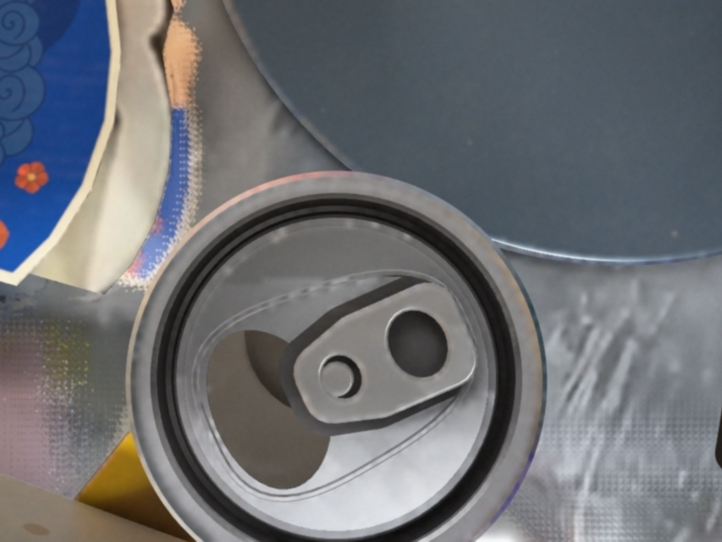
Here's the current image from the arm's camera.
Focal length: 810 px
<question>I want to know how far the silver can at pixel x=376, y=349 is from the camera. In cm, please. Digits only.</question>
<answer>9.9</answer>
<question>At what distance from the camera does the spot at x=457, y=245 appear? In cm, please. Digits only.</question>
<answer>10.4</answer>
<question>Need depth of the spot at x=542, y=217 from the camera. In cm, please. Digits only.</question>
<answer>23.1</answer>
